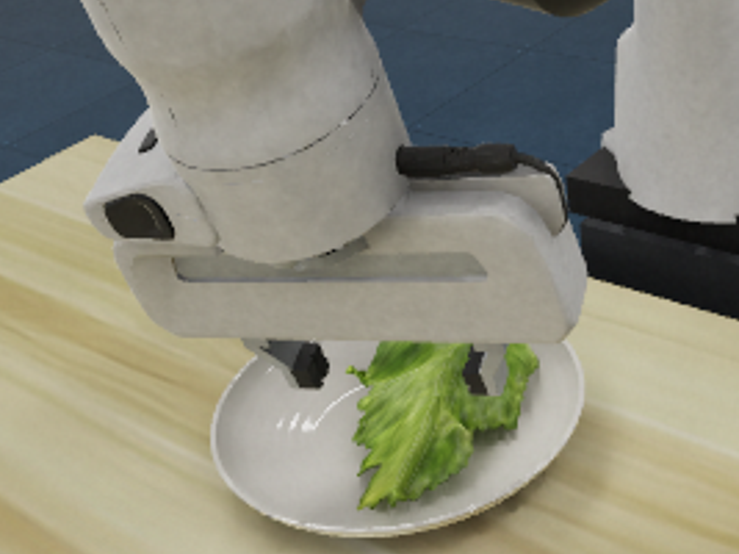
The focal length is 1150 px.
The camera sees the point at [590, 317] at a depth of 0.658 m.
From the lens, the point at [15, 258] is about 0.846 m away.
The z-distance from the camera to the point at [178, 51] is 0.377 m.
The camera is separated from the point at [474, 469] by 0.554 m.
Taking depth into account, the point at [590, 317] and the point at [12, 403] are 0.343 m apart.
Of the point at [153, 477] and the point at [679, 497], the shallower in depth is the point at [679, 497].
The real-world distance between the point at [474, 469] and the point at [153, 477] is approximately 0.173 m.
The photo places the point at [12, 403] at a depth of 0.690 m.
